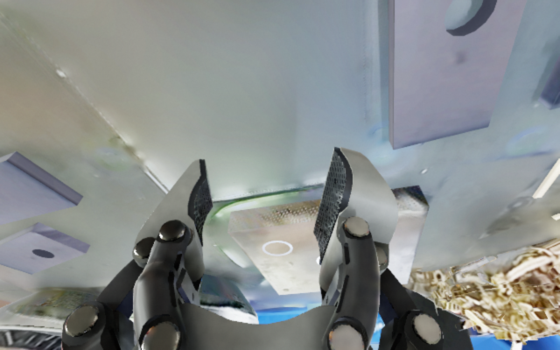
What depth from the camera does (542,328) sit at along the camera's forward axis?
0.254 meters

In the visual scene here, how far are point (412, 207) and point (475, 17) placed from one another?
11.5 centimetres

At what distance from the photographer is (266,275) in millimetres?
263

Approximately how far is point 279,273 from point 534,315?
25.4 centimetres

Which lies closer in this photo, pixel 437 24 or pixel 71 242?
pixel 437 24

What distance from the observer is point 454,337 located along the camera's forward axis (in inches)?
12.21

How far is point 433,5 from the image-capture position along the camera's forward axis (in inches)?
3.96

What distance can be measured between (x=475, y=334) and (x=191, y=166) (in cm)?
39.7

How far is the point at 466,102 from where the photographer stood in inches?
5.17

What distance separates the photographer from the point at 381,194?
0.283 ft

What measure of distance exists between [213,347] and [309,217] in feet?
0.453

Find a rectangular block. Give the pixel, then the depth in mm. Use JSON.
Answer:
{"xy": [19, 246], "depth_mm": 242}

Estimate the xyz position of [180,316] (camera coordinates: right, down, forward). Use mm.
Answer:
(-25, 35, 63)

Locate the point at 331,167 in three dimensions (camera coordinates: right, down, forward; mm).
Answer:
(21, -3, 105)

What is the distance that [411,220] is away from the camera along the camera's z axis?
0.190m

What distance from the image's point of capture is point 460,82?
124 mm

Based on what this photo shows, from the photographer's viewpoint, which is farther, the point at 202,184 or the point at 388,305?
the point at 202,184

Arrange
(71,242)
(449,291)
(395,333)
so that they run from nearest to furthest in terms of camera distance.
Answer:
(395,333)
(71,242)
(449,291)
